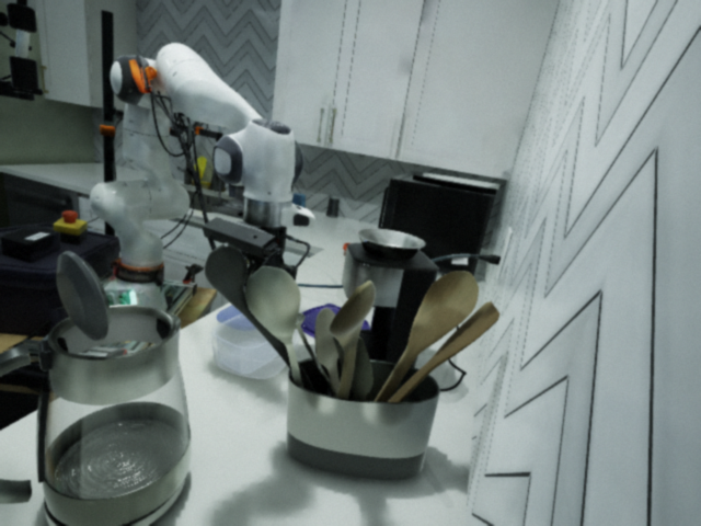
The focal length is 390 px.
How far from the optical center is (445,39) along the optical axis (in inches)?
60.80

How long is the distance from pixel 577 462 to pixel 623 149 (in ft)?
0.67

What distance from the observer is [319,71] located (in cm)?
174.2

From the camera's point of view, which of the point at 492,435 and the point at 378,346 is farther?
the point at 378,346

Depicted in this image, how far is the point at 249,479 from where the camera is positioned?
1.761 ft

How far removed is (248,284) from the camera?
467 millimetres

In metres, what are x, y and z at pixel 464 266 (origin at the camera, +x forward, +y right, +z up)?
(1.452, 0.424, -0.014)

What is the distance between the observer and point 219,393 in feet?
2.26

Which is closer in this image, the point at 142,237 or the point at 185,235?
the point at 142,237

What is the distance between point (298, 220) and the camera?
28.11 inches

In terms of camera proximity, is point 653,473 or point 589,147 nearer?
point 653,473

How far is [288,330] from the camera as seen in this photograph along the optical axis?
0.52 meters

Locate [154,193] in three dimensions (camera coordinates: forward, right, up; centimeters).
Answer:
(108.4, -54.0, 19.2)

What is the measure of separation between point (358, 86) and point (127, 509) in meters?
1.66

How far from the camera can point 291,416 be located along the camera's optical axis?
1.828 ft

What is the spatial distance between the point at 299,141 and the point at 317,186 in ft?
1.34

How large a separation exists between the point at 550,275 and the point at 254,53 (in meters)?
2.23
